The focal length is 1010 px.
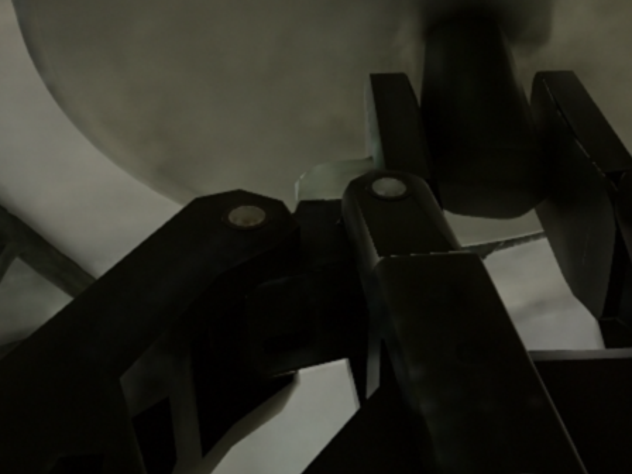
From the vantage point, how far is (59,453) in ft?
0.285

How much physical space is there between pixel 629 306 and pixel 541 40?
60 mm

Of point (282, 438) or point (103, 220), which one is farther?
point (282, 438)

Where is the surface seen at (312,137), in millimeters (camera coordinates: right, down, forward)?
(-1, -19, 196)

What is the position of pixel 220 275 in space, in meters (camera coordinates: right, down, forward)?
(-0.011, 0.004, 0.112)

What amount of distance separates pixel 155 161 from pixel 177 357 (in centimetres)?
10.3

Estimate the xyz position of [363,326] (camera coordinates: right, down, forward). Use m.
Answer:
(0.006, 0.011, 0.129)

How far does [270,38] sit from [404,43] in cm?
2.3

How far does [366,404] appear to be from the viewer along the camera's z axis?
0.097 meters

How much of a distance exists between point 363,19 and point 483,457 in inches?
4.12

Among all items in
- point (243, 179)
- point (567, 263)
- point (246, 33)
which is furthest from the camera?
point (243, 179)

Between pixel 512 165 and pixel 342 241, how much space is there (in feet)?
0.128

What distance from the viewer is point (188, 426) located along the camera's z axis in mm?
112

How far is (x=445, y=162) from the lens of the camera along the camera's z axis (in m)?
0.153

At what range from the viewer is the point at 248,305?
0.121 metres

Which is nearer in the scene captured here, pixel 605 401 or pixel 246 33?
pixel 605 401

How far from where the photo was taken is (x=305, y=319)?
0.125 meters

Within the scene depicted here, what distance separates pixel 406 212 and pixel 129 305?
36 millimetres

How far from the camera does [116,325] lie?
0.103 metres

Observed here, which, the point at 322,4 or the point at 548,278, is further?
the point at 548,278

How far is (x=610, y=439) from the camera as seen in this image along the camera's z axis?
91 millimetres

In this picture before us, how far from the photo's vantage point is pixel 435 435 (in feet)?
0.276

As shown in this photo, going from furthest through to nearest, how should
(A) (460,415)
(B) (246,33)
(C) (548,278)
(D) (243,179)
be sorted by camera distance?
(C) (548,278), (D) (243,179), (B) (246,33), (A) (460,415)
